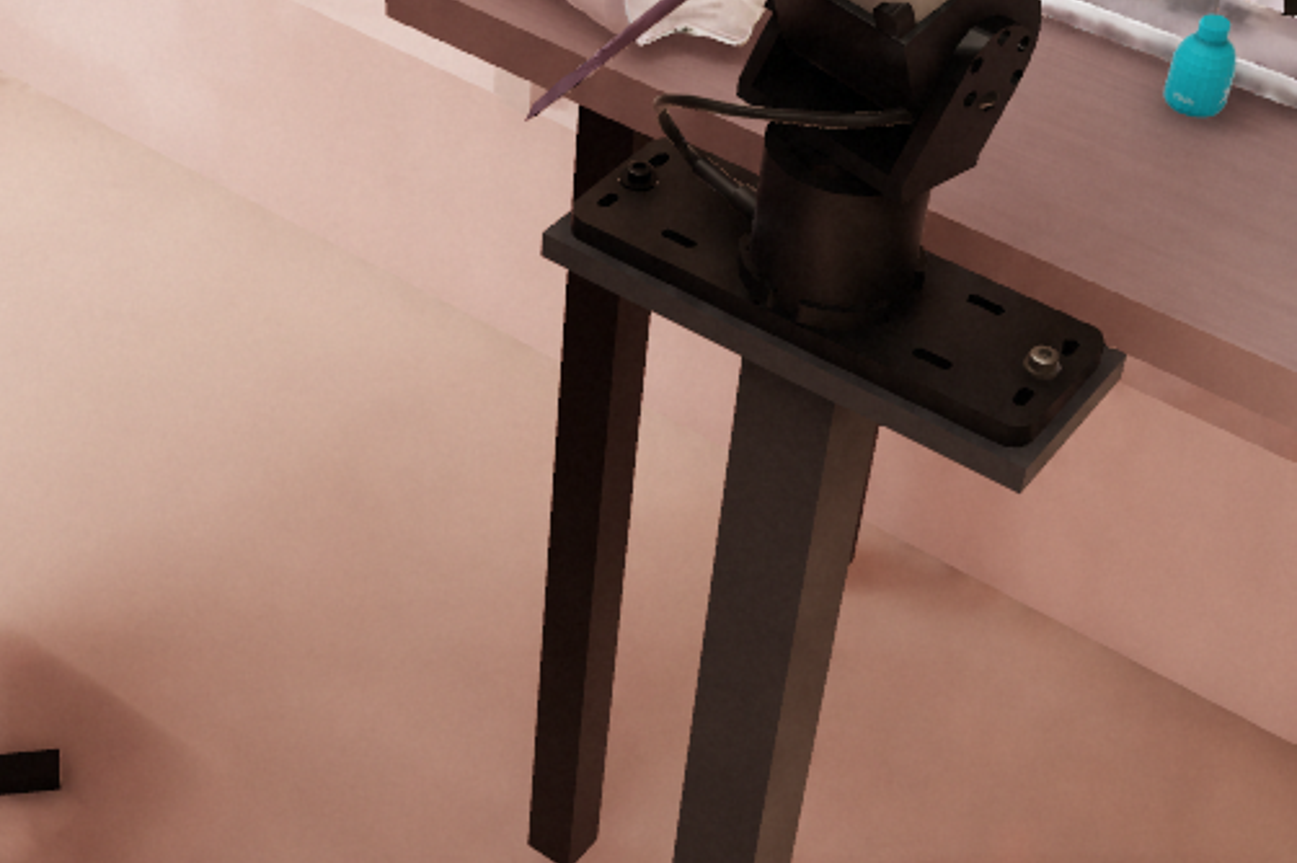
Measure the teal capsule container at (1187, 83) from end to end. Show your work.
Physical size ≈ 3.2 cm
Edges: (1190, 115), (1209, 44)
Apparent size = sqrt((1209 - 1190)^2 + (115 - 44)^2) = 73 px
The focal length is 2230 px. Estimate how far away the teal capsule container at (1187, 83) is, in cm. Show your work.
Distance from the camera = focal length * physical size / apparent size = 2230 * 3.2 / 73 = 97.8 cm
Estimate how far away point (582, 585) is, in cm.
136.1
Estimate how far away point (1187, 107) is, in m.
0.963
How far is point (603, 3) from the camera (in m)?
0.991
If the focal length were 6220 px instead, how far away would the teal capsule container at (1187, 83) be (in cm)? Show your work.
Distance from the camera = focal length * physical size / apparent size = 6220 * 3.2 / 73 = 272.7 cm
